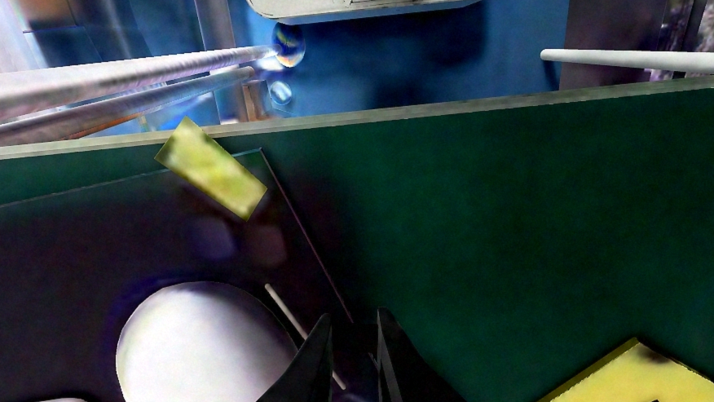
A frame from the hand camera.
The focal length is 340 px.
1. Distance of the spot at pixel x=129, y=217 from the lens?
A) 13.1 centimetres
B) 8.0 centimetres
A
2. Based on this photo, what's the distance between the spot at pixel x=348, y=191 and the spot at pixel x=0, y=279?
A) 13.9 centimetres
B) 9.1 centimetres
A
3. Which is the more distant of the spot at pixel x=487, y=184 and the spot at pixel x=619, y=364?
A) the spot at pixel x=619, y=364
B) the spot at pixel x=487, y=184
A
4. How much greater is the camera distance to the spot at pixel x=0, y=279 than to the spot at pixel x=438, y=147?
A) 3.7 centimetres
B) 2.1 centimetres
B
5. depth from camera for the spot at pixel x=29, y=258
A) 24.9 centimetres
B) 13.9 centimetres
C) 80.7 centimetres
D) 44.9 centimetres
B
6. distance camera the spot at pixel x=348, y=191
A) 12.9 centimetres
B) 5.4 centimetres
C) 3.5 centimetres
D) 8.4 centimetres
A
